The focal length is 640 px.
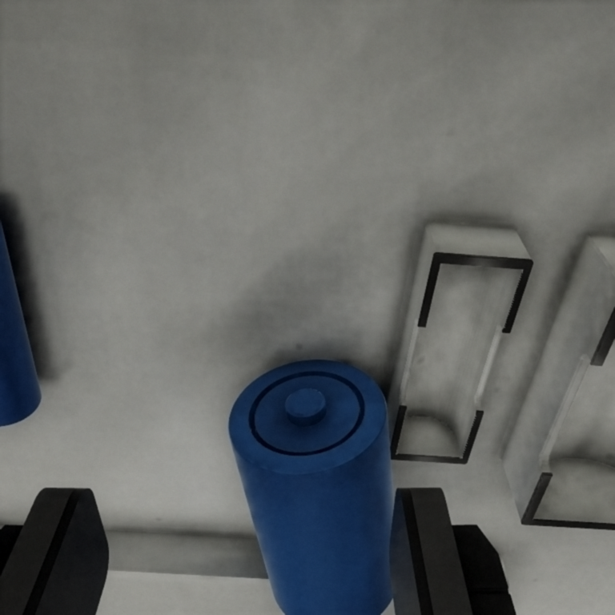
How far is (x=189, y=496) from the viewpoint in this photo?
174 millimetres

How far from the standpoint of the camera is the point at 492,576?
0.090 metres

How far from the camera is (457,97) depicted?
0.365ft

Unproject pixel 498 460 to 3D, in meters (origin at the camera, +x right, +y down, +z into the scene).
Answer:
(0.049, 0.040, 0.165)

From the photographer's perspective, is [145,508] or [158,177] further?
[145,508]

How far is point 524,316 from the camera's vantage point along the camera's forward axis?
0.454 feet

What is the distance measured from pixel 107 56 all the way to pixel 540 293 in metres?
0.096

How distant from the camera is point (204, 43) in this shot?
0.106 meters

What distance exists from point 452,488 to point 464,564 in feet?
0.269

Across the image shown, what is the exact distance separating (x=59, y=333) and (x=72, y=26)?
0.066 meters

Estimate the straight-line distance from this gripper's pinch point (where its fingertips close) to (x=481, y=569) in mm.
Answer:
37

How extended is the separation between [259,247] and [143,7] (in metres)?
0.048

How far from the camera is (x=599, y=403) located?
5.99 inches

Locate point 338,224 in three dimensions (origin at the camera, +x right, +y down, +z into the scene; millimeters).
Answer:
(6, -16, 126)

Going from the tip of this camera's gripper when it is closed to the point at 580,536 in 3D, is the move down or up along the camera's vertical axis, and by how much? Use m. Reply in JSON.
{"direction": "down", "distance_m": 0.028}

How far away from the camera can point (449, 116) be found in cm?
11.3

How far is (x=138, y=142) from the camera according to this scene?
116 mm

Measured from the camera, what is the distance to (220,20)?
0.104 metres

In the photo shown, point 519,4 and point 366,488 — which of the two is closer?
point 519,4

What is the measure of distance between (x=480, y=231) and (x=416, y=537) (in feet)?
0.197

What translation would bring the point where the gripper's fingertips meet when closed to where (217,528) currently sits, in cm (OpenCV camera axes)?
(-1.6, 2.5, 7.9)

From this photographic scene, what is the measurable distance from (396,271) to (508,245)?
0.023m

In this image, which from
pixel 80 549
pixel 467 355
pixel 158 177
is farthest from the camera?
pixel 467 355

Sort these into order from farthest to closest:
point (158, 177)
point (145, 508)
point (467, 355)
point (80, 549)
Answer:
point (145, 508) → point (467, 355) → point (158, 177) → point (80, 549)

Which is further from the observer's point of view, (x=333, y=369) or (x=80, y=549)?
(x=333, y=369)

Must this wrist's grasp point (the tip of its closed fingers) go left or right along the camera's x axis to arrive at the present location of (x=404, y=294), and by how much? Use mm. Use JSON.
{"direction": "right", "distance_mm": 31}

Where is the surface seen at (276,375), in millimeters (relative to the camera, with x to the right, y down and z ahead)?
(-7, 15, 142)
